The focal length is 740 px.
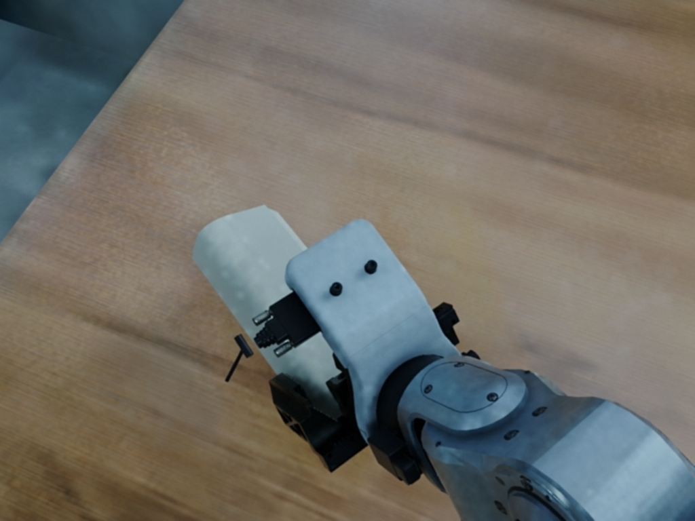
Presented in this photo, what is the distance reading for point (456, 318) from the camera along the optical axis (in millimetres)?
395

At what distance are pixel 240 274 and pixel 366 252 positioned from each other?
131mm

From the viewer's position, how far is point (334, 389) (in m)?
0.368

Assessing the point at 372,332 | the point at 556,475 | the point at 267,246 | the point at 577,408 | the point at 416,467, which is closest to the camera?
the point at 556,475

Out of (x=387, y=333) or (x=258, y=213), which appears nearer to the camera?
(x=387, y=333)

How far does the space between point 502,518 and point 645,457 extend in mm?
64

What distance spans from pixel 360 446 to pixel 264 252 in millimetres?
147

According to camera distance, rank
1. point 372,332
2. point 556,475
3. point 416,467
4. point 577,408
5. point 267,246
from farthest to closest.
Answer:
point 267,246 → point 372,332 → point 416,467 → point 577,408 → point 556,475

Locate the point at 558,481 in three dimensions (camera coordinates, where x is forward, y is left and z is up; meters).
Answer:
(0.227, -0.064, -0.068)

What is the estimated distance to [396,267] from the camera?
35.0cm

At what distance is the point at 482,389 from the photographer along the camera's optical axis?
0.285 metres

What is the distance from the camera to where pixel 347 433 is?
379mm

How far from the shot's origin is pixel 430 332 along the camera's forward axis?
35.3cm

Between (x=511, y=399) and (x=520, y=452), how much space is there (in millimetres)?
34

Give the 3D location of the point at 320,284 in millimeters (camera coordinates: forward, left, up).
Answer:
(342, 13, -11)

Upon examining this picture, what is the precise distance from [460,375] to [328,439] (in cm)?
10.5

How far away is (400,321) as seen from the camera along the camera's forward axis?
34.3cm

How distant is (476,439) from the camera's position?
0.273 m

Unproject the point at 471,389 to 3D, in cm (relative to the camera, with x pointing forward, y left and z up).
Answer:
(28.8, -4.8, -5.0)

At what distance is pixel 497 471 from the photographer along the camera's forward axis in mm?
252

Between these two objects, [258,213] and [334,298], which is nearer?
[334,298]

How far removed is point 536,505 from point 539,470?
12 mm

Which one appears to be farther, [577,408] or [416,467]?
[416,467]
